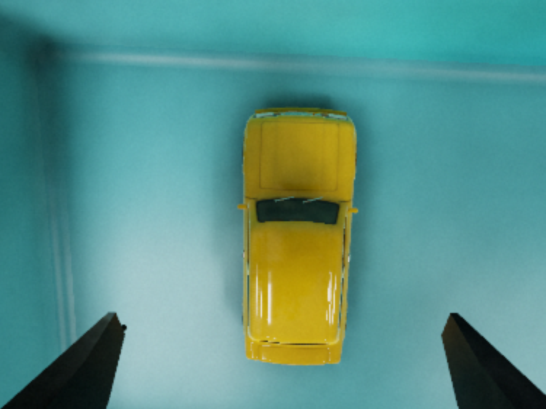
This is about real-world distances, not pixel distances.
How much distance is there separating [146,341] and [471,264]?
6.22 inches

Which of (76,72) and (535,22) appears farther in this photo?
(76,72)

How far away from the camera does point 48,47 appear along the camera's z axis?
156 mm

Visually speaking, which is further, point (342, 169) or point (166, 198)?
point (166, 198)

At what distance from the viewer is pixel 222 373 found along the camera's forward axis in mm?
182

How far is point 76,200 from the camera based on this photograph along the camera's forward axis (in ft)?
0.56

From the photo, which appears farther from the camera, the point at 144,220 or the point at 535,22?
the point at 144,220

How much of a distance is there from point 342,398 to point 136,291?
0.11m

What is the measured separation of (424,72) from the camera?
0.483 feet

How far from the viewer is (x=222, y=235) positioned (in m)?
0.17

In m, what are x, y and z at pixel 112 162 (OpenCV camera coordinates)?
(-0.071, -0.019, 0.166)

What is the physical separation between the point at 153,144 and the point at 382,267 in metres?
0.12

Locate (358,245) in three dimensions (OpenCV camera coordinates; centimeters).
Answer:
(3.9, 1.8, 16.4)

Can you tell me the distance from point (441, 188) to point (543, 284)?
0.07 meters

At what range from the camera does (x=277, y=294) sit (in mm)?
129

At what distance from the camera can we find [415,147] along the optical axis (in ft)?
0.50

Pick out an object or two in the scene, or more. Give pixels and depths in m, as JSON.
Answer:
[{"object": "yellow toy car", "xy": [294, 230], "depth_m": 0.125}]

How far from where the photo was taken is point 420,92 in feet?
0.49
